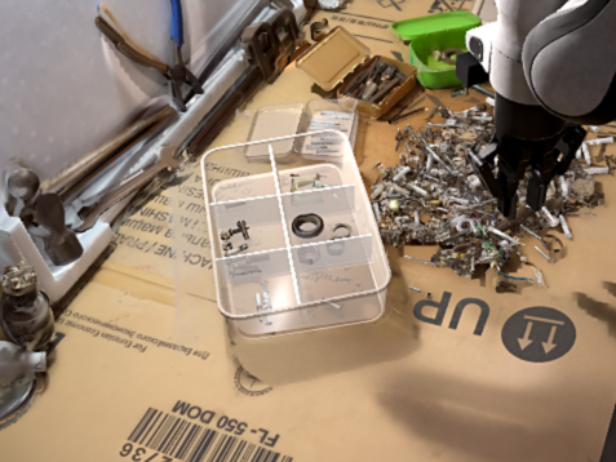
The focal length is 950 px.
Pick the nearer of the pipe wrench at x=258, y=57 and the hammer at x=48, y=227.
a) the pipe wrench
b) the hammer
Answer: b
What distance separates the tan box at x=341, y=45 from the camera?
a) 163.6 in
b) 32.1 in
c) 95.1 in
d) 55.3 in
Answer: d
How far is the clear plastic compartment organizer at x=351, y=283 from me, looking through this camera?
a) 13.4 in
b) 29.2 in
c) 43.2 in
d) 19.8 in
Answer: c
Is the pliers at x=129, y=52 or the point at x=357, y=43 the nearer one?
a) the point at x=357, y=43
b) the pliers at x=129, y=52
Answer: b
